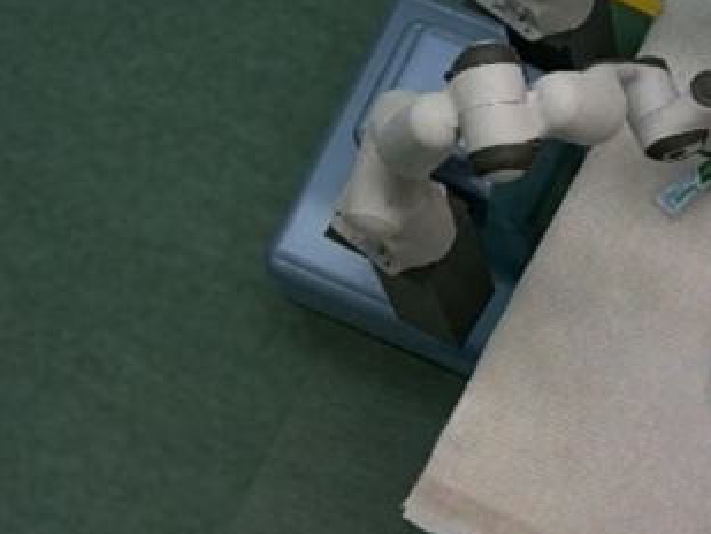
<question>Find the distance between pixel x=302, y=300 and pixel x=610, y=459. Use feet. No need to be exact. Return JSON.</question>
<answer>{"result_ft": 3}</answer>
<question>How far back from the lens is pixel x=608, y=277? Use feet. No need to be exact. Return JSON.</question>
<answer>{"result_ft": 15}</answer>
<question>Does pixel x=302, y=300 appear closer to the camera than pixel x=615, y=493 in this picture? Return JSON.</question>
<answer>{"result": false}</answer>
